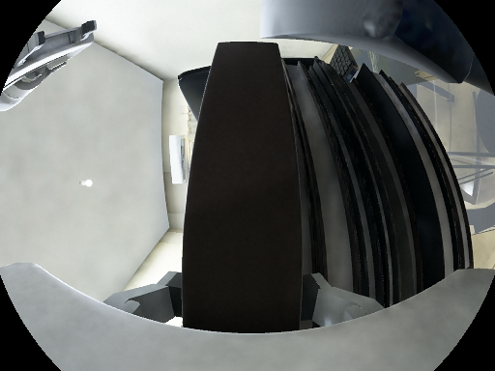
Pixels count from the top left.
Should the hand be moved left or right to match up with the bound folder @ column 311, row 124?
right
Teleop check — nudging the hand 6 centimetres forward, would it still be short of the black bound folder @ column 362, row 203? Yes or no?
no
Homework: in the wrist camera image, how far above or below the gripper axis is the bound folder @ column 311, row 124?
up: 10.9 centimetres
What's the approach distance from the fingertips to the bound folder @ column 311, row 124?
7.5 centimetres
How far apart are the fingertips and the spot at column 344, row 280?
6.7 centimetres
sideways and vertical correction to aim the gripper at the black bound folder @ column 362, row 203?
right: 8.7 centimetres and up: 3.8 centimetres
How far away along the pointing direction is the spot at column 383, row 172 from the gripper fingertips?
4.2 centimetres
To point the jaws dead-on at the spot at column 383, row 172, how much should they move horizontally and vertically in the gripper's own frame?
right: 11.6 centimetres and up: 6.3 centimetres
